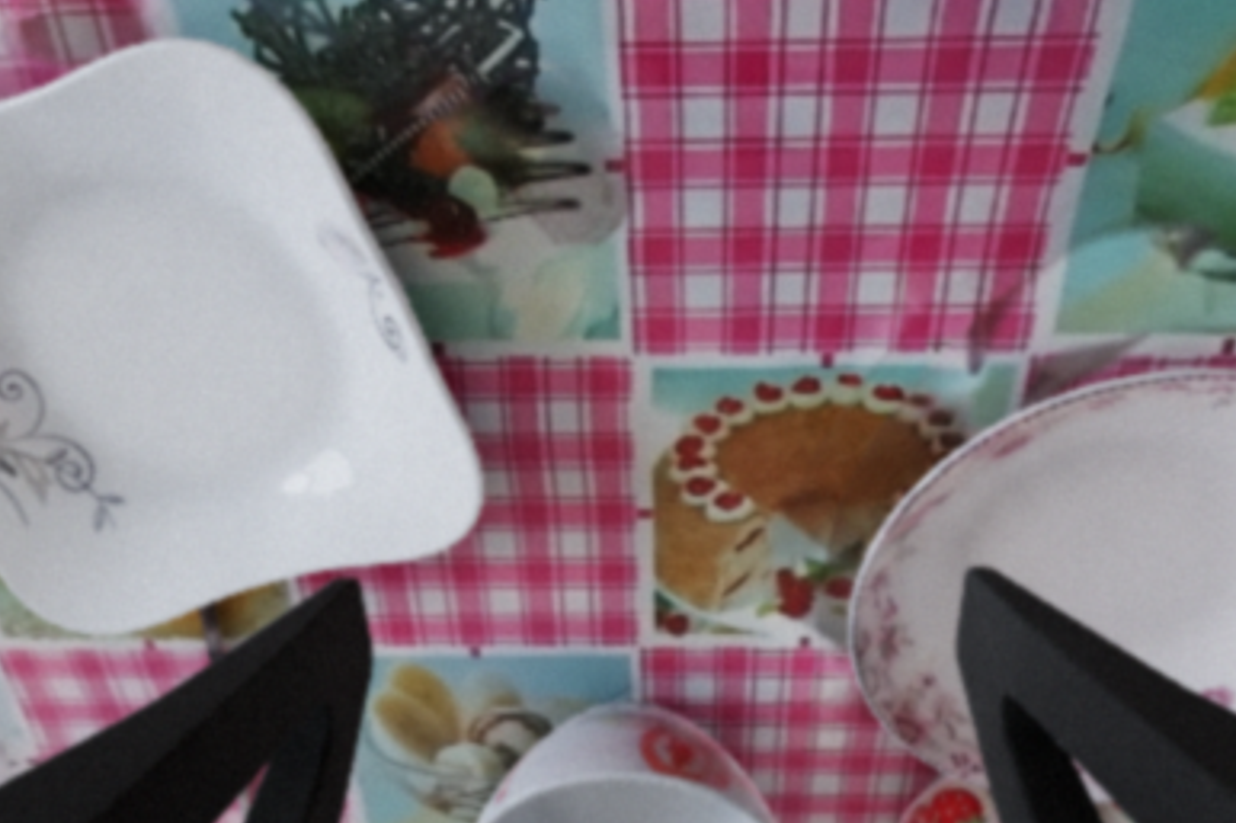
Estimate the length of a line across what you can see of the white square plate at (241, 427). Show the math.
True size ≈ 16.9 cm
Edge pixels: (15, 96), (208, 603)
Size in the image = √((208 − 15)² + (603 − 96)²) = 542 px
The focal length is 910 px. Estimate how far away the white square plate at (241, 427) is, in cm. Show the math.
Distance = focal length × true size / size in the image = 910 × 16.9 / 542 = 28.4 cm
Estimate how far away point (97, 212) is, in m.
0.264
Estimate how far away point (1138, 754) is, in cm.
7.4
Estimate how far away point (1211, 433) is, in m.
0.280
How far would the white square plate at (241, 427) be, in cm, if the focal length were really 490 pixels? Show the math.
Distance = focal length × true size / size in the image = 490 × 16.9 / 542 = 15.3 cm
